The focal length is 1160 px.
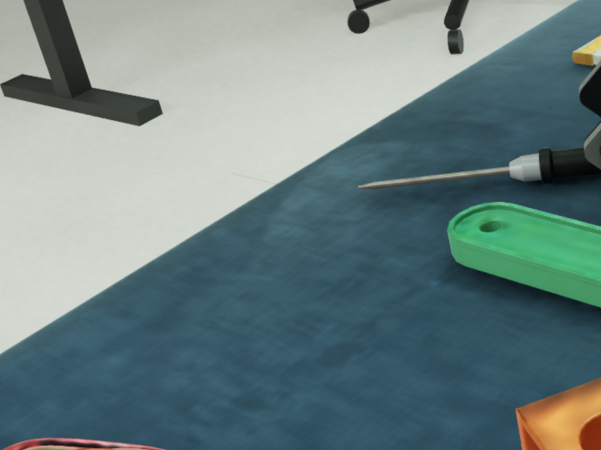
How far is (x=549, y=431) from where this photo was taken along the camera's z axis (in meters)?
0.189

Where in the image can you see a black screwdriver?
[550, 162]

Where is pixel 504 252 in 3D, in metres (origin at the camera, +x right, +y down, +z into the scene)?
(0.067, 0.009, 0.380)

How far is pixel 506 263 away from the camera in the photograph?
38.1 cm

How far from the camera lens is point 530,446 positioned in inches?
7.79

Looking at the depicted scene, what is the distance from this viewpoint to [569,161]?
437mm

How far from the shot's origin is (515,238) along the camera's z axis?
0.390m

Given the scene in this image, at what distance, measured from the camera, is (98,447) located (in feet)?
0.917

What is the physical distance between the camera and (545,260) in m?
0.369

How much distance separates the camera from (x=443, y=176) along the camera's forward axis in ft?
1.491
